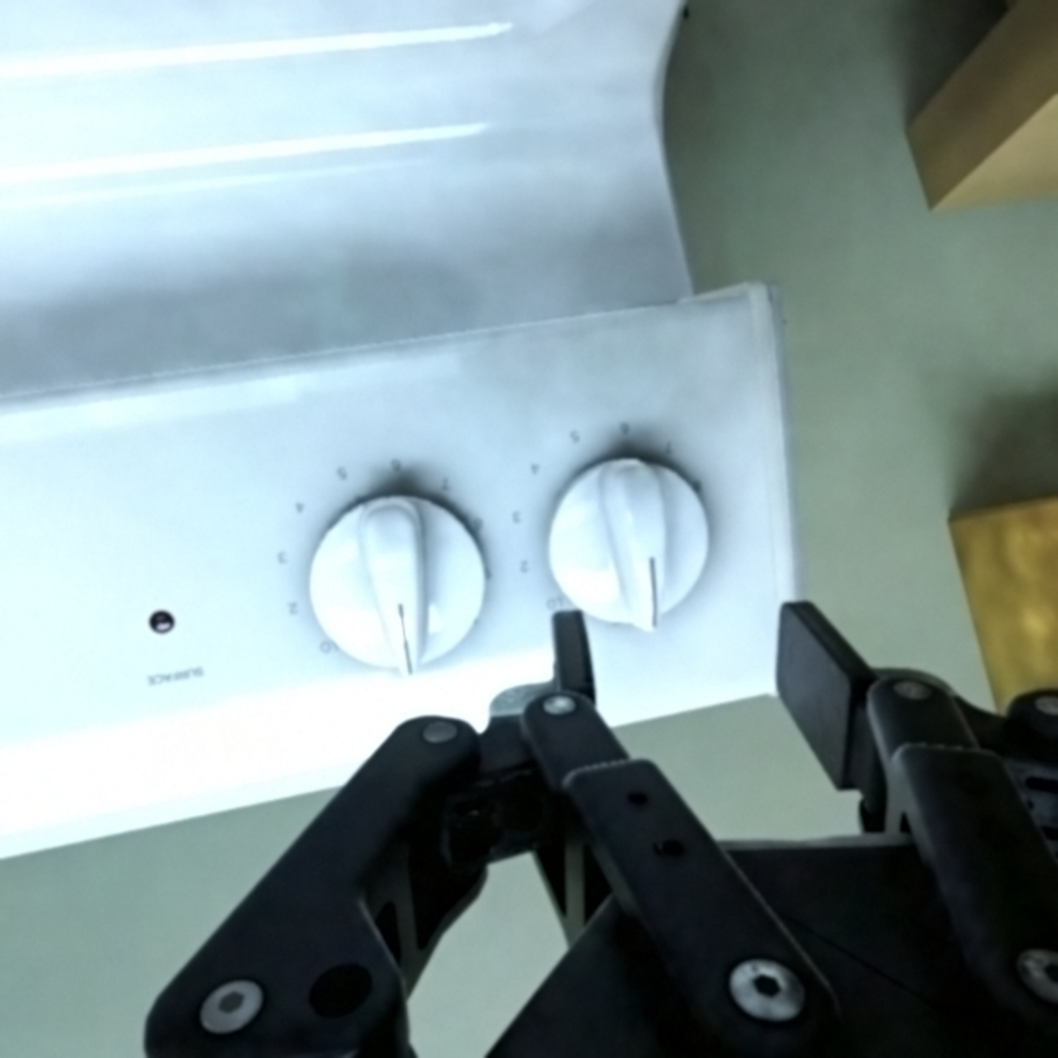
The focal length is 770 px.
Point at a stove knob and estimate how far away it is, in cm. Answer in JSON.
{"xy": [404, 600], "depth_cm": 21.3}
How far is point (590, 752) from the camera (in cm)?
10.6
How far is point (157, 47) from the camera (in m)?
0.25
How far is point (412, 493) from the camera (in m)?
0.24
